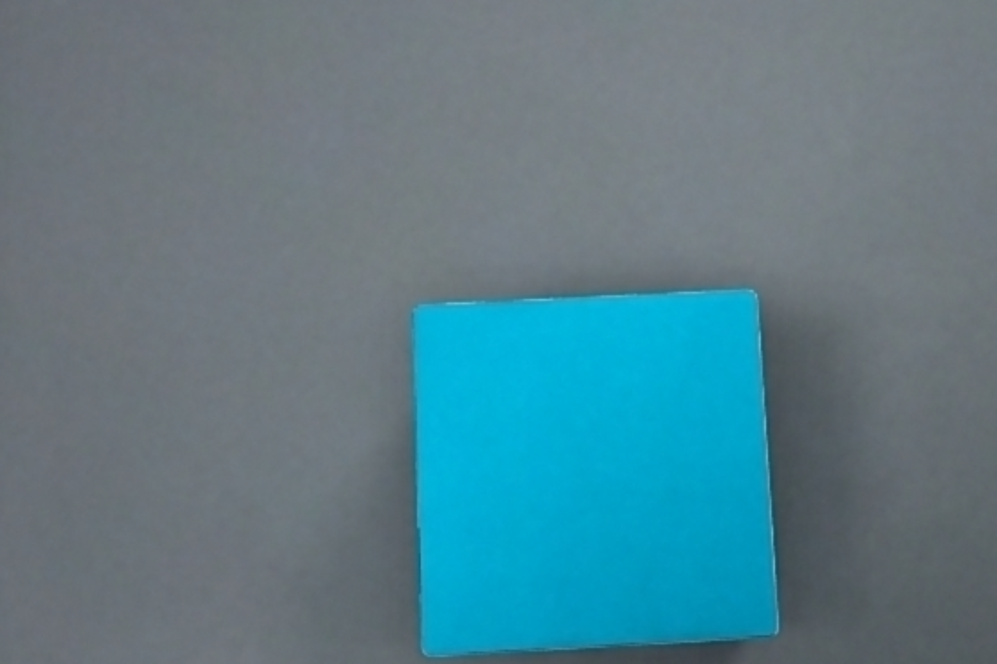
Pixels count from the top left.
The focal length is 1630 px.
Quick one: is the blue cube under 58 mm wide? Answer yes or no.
Yes.

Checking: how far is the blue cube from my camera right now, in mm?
Approximately 184 mm.

